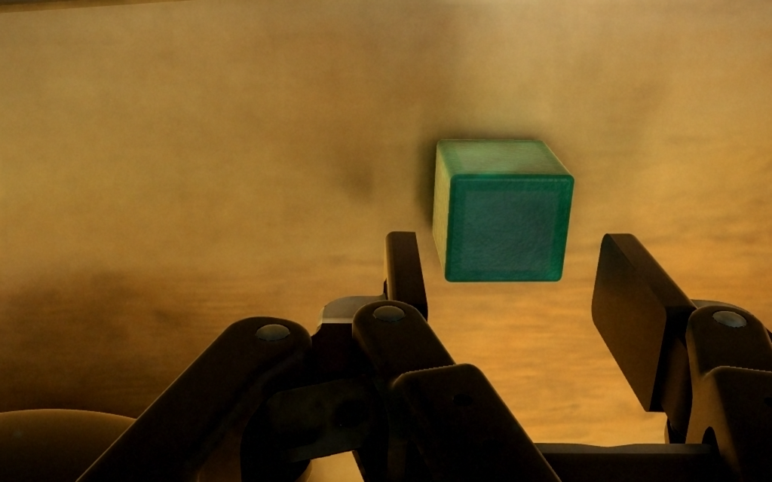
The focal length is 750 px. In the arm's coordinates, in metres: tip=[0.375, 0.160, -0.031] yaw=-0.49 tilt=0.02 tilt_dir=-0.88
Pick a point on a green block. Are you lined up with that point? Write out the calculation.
Green block: pixel (488, 212)
Going straight down, the gripper lands at: (496, 252)
Gap right in the picture ≈ -0.003 m
Gap up in the picture ≈ 0.010 m
Picture right, in the arm's axes = (cos(yaw), sin(yaw)) = (cos(-0.49), sin(-0.49)) = (0.882, -0.471)
Picture up, in the arm's axes = (-sin(yaw), cos(yaw)) = (0.471, 0.882)
Move = gap right × picture right + gap up × picture up = -0.003 × (0.882, -0.471) + 0.010 × (0.471, 0.882) = (0.002, 0.010) m
New position = tip + move = (0.375, 0.160) + (0.002, 0.010) = (0.377, 0.170) m
Length of the move = √(0.002² + 0.010²) = 0.010 m
Lined up (within 0.02 m)? 0.010 < 0.02, so yes
